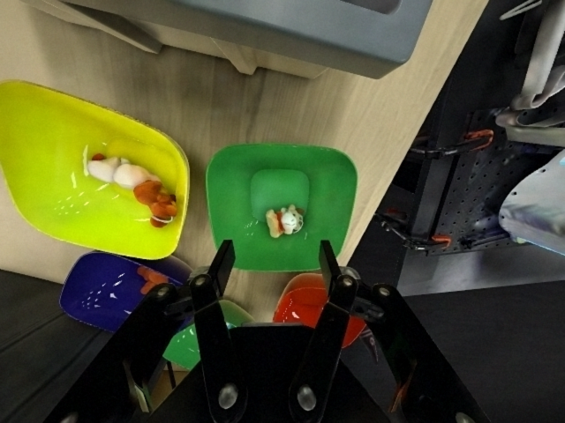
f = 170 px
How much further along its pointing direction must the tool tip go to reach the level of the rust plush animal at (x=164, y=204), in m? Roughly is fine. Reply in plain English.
In the gripper's forward direction, the gap from the tips to the rust plush animal at (x=164, y=204) measures 0.11 m.
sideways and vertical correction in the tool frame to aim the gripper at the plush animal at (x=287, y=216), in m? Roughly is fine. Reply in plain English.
The alignment correction needed for the plush animal at (x=287, y=216) in the gripper frame is 0.01 m right and 0.05 m down.
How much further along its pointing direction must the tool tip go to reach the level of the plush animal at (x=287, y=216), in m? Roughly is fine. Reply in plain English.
In the gripper's forward direction, the gap from the tips to the plush animal at (x=287, y=216) measures 0.13 m.
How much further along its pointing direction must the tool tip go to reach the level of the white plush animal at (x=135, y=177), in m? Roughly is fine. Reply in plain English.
In the gripper's forward direction, the gap from the tips to the white plush animal at (x=135, y=177) measures 0.12 m.
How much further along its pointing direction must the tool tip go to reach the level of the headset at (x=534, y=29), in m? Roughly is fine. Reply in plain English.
In the gripper's forward direction, the gap from the tips to the headset at (x=534, y=29) measures 0.18 m.
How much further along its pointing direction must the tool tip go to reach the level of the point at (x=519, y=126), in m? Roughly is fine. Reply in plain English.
In the gripper's forward direction, the gap from the tips to the point at (x=519, y=126) measures 0.16 m.
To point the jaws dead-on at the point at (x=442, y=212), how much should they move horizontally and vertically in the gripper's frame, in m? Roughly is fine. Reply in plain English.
The in-plane displacement from the gripper axis to the point at (x=442, y=212) amounts to 0.34 m right and 0.08 m down.
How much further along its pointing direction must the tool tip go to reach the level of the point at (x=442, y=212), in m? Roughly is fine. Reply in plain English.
In the gripper's forward direction, the gap from the tips to the point at (x=442, y=212) measures 0.20 m.
